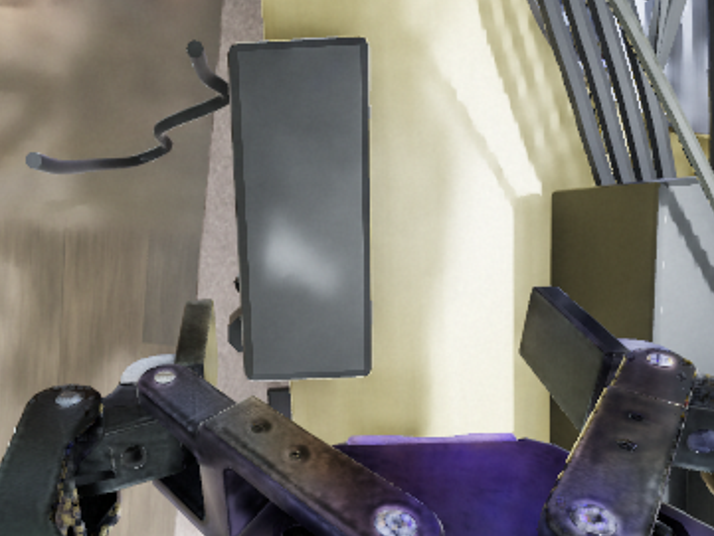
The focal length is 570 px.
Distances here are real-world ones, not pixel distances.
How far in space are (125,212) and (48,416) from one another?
37.93 inches

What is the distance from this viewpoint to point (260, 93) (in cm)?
26.1

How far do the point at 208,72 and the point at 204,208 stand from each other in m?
0.673

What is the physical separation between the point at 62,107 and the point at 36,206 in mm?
179

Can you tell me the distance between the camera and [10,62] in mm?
921

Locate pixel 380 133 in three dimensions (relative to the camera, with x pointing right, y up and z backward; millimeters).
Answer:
(9, 68, -306)

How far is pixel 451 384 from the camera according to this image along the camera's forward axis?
0.324 meters

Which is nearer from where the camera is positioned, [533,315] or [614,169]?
[533,315]

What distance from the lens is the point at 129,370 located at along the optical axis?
4.66 inches

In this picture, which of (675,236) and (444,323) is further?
(444,323)

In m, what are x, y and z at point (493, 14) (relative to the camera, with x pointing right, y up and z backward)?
(0.063, 0.123, -0.310)

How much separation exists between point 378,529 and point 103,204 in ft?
3.344

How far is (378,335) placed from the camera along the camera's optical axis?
0.315 meters

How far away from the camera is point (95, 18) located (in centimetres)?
94.2

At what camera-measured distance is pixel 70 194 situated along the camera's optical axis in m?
0.956

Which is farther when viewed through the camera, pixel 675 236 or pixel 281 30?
pixel 281 30

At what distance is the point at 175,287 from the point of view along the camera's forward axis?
3.295ft
